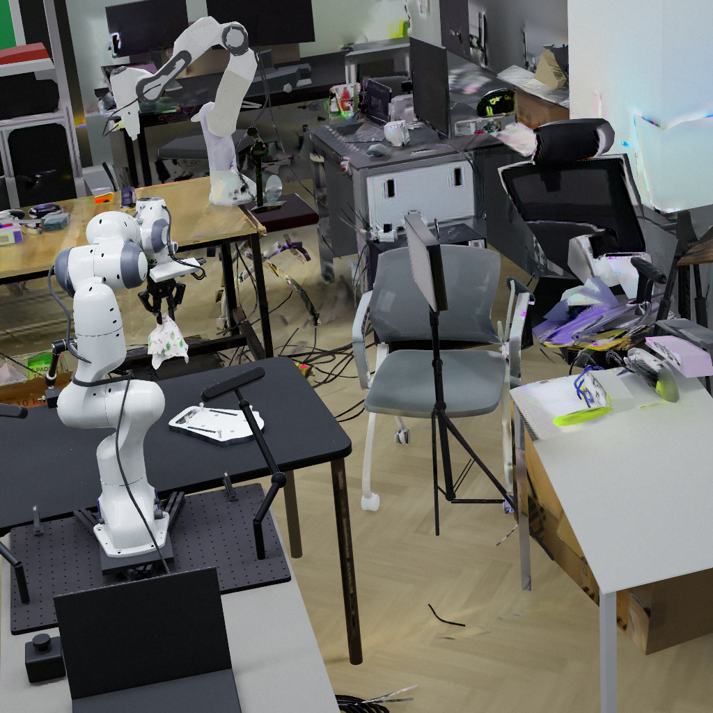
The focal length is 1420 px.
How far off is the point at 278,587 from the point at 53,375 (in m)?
1.285

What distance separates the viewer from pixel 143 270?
3.324 metres

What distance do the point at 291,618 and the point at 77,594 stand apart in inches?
20.13

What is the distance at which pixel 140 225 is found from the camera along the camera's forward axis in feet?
12.096

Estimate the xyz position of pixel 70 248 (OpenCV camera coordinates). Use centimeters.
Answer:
(-67.2, -25.3, 333.6)

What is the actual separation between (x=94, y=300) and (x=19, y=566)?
0.638m

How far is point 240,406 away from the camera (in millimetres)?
3516

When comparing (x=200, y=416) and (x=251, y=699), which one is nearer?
(x=251, y=699)

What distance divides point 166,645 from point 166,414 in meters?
1.273

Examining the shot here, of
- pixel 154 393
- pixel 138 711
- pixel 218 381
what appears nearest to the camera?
pixel 138 711

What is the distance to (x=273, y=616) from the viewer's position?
3.208 m

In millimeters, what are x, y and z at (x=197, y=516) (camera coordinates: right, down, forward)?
(-405, 408, 3611)

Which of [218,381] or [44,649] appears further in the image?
[218,381]

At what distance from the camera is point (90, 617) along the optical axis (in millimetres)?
2948

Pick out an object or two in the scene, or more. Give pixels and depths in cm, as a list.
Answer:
- white patterned cloth (161, 344): 389.5 cm
- black articulated arm stand (51, 395): 427.3 cm
- white metal plate (230, 429): 400.5 cm

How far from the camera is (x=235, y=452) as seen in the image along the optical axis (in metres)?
3.918

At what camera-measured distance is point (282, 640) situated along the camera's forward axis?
312.4 cm

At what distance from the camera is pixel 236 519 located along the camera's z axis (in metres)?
3.582
